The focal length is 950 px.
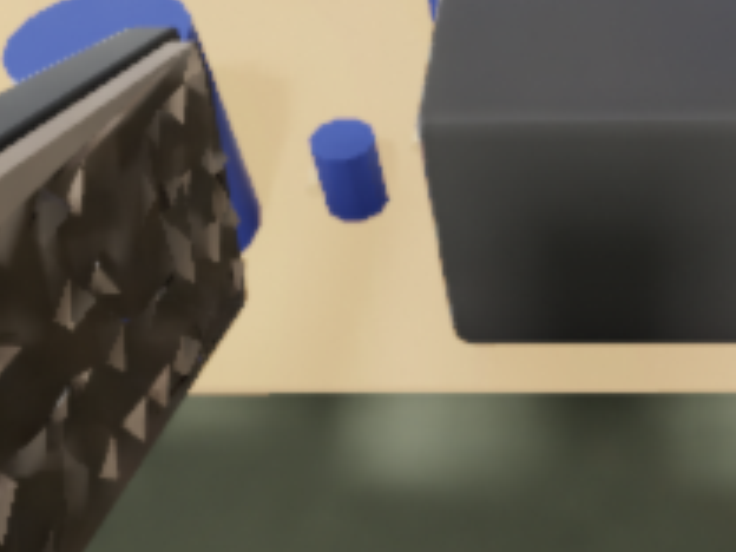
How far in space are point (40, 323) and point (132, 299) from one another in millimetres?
11

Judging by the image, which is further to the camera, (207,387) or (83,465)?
(207,387)

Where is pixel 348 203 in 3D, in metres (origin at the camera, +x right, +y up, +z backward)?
(-0.002, 0.011, -0.153)

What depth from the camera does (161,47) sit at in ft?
0.261

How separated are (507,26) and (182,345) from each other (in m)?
0.058

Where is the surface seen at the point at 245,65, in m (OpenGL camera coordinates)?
(-0.022, 0.040, -0.189)

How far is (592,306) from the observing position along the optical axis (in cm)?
12.3

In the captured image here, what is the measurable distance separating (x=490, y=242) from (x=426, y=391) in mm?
27

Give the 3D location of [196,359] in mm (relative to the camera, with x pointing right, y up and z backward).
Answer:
(-13, -7, -82)

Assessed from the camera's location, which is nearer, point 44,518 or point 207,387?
point 44,518

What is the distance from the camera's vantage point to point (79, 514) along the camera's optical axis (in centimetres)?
6.5

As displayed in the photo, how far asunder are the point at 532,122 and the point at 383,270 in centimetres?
5.1

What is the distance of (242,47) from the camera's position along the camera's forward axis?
19.3 centimetres

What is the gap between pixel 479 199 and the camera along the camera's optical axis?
111 mm

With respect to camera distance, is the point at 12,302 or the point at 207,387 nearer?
the point at 12,302

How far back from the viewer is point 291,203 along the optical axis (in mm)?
161

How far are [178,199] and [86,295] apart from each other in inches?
0.59

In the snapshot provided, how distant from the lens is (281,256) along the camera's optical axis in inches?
6.04

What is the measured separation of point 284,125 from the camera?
17.5 cm

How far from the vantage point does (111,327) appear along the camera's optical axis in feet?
0.223

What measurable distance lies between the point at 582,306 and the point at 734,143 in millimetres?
33
